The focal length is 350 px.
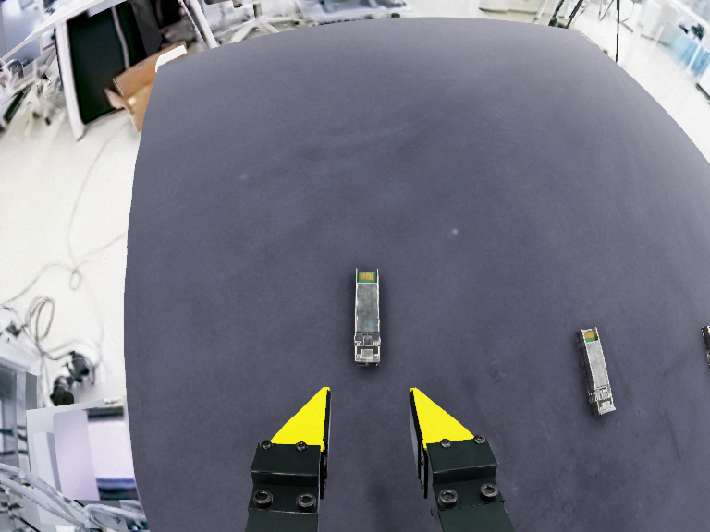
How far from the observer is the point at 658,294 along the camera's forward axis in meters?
0.204

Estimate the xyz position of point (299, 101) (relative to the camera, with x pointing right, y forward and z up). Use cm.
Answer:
(-5.2, 29.6, 15.4)

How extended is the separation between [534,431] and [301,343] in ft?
0.478

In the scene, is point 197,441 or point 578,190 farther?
point 578,190

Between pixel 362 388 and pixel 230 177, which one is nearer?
pixel 362 388

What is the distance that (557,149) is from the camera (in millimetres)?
273

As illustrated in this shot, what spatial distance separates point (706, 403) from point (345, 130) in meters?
0.384

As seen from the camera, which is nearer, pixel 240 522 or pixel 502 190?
pixel 240 522

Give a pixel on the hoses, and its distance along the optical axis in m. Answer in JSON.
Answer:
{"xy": [44, 505], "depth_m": 0.273}

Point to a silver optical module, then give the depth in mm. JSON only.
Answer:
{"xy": [601, 398], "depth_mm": 163}

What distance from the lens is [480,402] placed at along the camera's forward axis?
0.175 m

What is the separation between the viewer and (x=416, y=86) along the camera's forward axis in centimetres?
31.0

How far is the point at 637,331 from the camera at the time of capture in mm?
190

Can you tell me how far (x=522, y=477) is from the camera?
0.501 ft

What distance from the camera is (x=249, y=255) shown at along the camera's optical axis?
0.218m

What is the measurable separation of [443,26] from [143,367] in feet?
1.693

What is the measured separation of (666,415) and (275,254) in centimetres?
30.1

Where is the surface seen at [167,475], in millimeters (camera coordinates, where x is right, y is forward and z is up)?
(-106, 152, -119)

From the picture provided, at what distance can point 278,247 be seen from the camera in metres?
0.221
